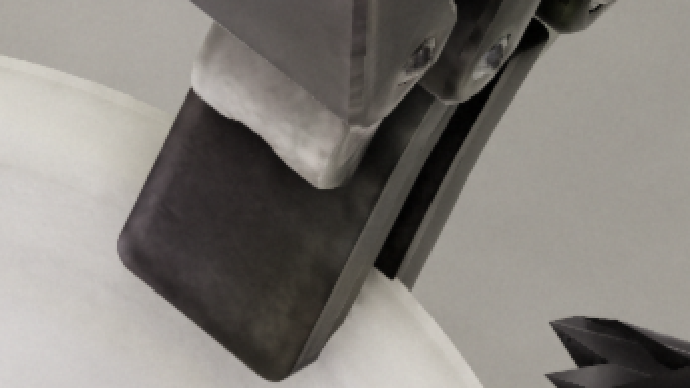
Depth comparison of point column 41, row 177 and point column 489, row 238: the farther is point column 489, row 238.
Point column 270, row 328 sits 0.543m from the camera.
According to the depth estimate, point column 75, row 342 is 0.563m from the camera.
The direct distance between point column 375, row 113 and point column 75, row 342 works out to 0.071m.
